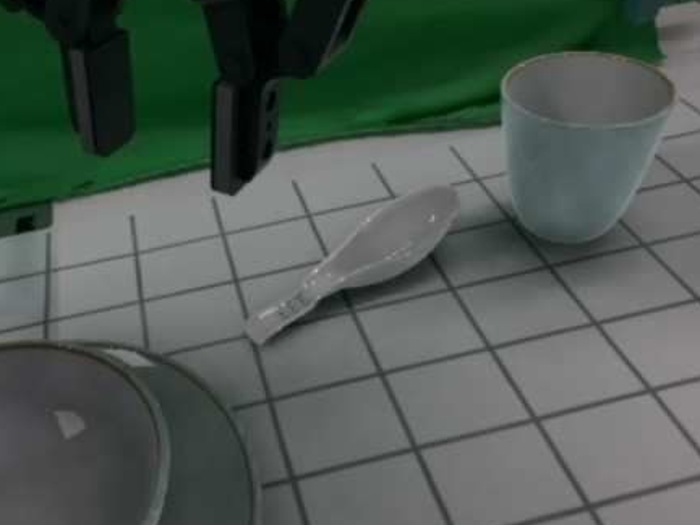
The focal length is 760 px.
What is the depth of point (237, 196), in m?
0.429
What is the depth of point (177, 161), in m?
0.456
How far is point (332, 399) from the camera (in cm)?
30.8
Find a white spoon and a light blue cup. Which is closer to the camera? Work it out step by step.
White spoon: at (410, 214), depth ≈ 37.0 cm
Light blue cup: at (580, 132), depth ≈ 30.9 cm
Compare the depths: 30.9 < 37.0
Answer: light blue cup
